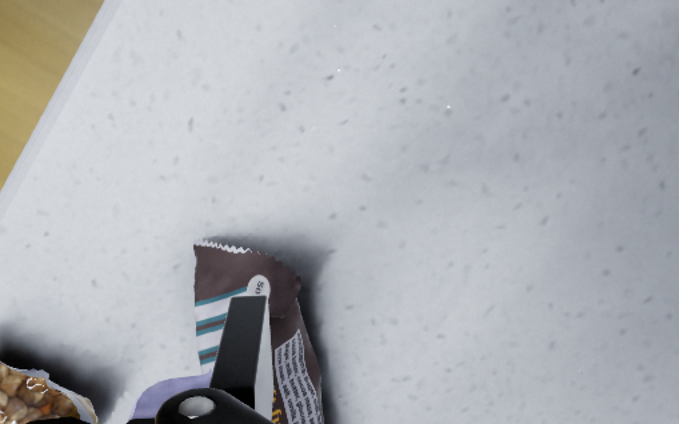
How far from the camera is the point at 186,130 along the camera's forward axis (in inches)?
9.72

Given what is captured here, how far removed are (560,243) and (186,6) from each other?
13.9 centimetres

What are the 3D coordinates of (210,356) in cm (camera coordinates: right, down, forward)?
(-4.0, 4.4, 24.5)

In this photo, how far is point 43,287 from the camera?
263 millimetres

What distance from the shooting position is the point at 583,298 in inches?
10.48

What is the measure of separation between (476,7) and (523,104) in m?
0.033

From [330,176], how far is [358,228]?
0.020 metres

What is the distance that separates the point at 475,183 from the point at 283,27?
0.077 metres

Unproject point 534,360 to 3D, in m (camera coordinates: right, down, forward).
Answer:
(0.065, 0.050, 0.273)

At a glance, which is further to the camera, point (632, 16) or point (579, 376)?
point (579, 376)

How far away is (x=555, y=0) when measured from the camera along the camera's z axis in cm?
23.7

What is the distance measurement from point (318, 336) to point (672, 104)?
0.133 meters

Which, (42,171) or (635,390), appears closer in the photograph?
(42,171)

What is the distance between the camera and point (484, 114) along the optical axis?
0.247 meters

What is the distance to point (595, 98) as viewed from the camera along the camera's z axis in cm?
24.6

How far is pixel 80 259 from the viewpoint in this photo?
260 millimetres

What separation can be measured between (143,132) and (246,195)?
37 millimetres

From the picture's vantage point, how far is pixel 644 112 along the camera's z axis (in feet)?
0.812

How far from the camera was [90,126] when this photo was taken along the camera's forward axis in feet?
0.807

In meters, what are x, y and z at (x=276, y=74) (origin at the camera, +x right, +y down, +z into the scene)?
(-0.019, -0.042, 0.242)

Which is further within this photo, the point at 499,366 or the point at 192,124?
the point at 499,366
